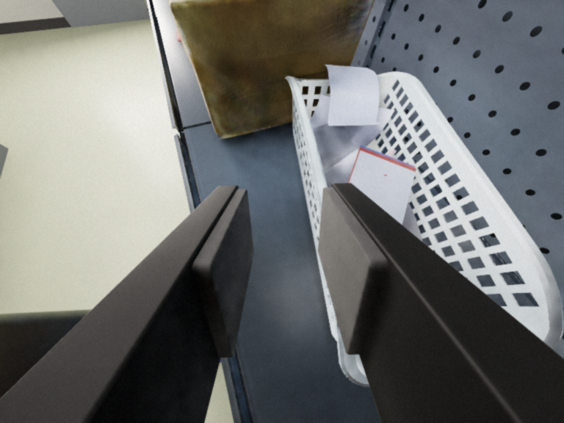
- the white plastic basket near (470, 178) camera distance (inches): 5
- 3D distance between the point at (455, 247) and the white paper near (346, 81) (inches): 7
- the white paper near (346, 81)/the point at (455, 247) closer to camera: point at (455, 247)
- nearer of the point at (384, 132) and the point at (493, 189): point at (493, 189)
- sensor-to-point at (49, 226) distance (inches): 50
